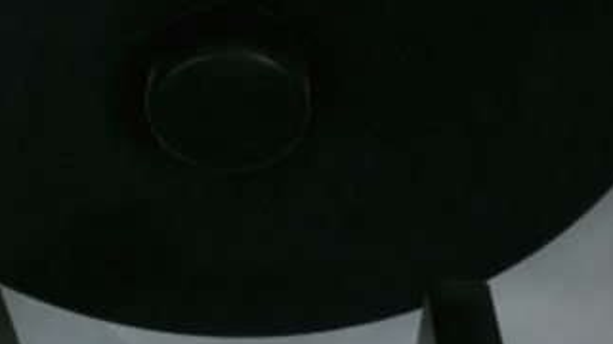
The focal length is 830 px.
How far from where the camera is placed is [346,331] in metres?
0.23

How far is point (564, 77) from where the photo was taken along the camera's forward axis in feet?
0.46

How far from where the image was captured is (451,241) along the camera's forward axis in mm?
170

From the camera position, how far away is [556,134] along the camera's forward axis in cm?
15.0

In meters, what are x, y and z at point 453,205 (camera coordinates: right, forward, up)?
(0.029, 0.162, -0.006)

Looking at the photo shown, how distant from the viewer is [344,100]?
143mm

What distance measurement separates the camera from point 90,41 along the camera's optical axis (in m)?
0.13

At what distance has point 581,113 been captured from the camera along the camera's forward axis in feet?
0.48

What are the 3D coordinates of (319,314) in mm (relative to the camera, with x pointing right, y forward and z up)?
(3, 186, -31)

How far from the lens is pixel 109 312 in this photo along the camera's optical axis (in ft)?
0.60

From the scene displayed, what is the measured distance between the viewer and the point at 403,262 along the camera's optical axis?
174mm

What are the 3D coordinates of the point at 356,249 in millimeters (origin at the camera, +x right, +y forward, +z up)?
(10, 171, -16)
